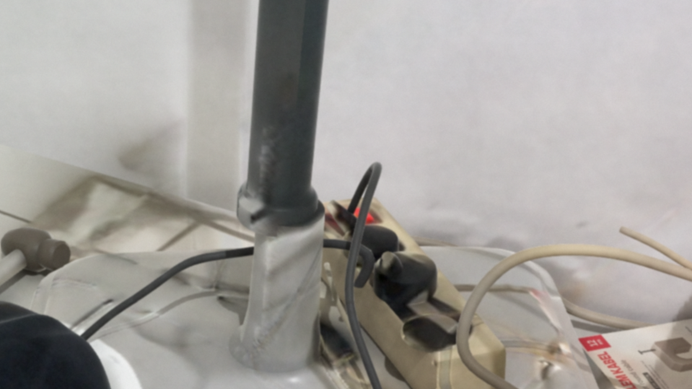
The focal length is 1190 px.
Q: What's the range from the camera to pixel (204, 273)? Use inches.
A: 29.2 inches
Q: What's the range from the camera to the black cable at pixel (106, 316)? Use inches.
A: 26.1 inches
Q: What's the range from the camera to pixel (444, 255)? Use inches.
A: 30.2 inches
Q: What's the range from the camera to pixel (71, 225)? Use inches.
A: 35.7 inches
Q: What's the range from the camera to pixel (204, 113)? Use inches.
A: 35.6 inches
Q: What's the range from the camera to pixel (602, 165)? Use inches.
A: 30.1 inches
